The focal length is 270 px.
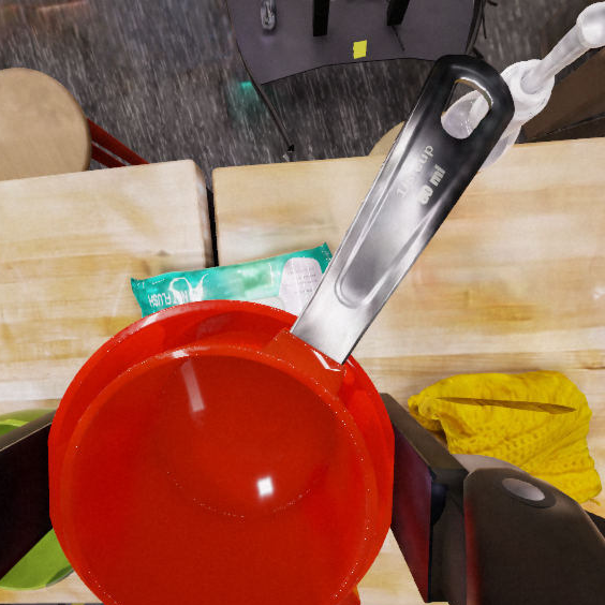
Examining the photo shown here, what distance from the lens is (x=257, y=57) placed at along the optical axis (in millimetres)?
1009

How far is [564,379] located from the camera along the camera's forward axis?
0.304 m

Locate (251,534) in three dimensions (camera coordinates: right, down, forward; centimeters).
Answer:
(-1.5, 6.6, 7.4)

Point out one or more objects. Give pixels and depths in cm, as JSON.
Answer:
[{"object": "red measuring cup", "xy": [160, 487], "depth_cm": 7.4}]

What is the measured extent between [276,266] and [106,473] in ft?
0.818

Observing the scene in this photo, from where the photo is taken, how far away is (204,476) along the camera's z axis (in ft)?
0.261

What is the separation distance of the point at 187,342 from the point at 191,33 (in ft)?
5.684

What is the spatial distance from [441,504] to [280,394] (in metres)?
0.048

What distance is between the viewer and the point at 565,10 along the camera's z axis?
43.86 inches

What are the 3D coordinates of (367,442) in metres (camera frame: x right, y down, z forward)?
(0.016, 0.036, 0.069)

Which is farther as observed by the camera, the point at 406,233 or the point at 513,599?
the point at 406,233

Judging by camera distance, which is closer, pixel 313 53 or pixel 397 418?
pixel 397 418

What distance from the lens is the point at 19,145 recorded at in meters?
0.625

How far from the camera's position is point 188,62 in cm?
123.0

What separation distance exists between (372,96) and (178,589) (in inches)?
61.93

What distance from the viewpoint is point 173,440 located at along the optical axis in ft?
0.260

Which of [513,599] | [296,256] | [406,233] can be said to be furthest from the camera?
[296,256]

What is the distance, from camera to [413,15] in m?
1.008
